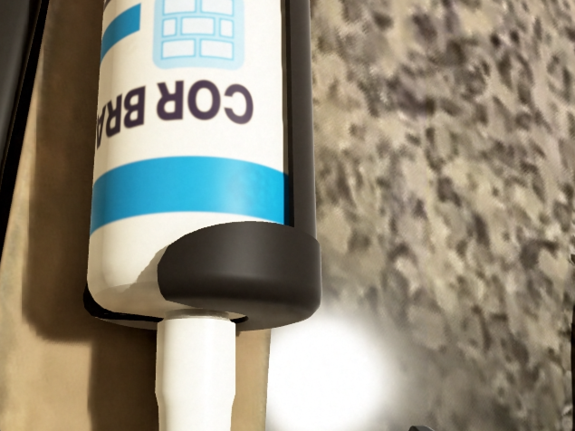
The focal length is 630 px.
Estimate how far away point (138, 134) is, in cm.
12.5
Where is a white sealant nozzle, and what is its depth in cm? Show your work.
Location: (191, 388)
Edges: (159, 420), (230, 420)
Span in the image = 230 − 159 = 71 px
Physical span ≈ 1.5 cm
Distance = focal length × physical span / span in the image = 630 × 1.5 / 71 = 13.3 cm
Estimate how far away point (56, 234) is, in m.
0.160
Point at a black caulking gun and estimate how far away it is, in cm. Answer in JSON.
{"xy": [259, 277], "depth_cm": 11.5}
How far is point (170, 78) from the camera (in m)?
0.126
